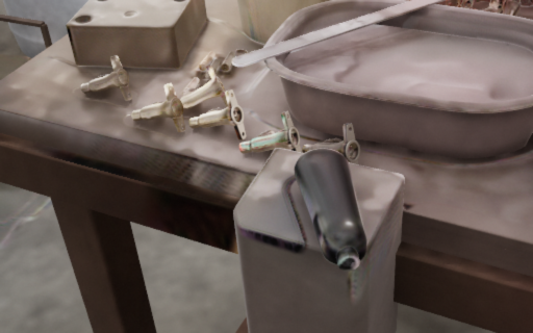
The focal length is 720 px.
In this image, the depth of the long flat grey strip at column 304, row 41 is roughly 51.2 centimetres.
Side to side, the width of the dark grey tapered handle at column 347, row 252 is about 2.6 centimetres.
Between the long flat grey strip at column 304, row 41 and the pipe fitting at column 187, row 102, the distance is 9.8 centimetres.
